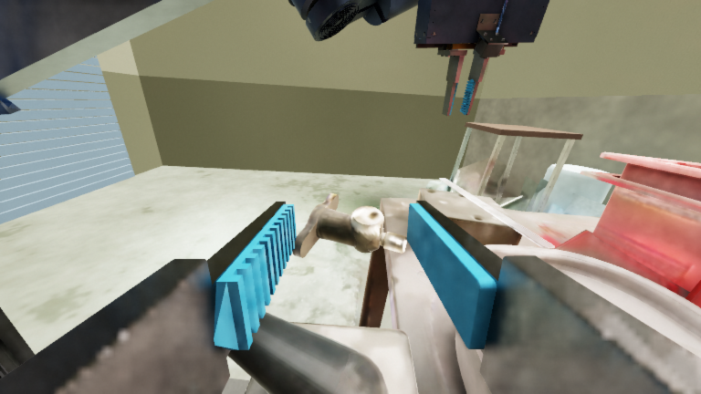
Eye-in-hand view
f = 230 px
The spot at 32,333 and the flanged fitting at 357,231: which one is nearer to the camera?
a) the flanged fitting at 357,231
b) the spot at 32,333
a
How far into the scene is the spot at 23,48, counting from the camera?
a) 0.039 m
b) 0.130 m
c) 0.087 m
d) 0.058 m
c
For this image, determine the depth of the spot at 584,279.
a) 0.022 m
b) 0.160 m
c) 0.043 m
d) 0.083 m
b
In this photo, does the spot at 374,337 lie less than 0.3 m from the point the shot was taken from?
a) No
b) Yes
b
What is the true 3D distance from the flanged fitting at 357,231 to the spot at 590,175?
a) 0.182 m
b) 0.256 m
b
The spot at 484,212 and the spot at 23,48: distance?
a) 0.354 m
b) 0.118 m
c) 0.612 m
d) 0.205 m
a
Compute the norm of the vector from the spot at 374,337 to the spot at 584,279.
a) 0.076 m
b) 0.109 m
c) 0.053 m
d) 0.156 m
d
What is the true 3D distance from the spot at 418,242 to the spot at 32,333?
a) 4.316 m
b) 1.142 m
c) 1.779 m
d) 2.771 m
c
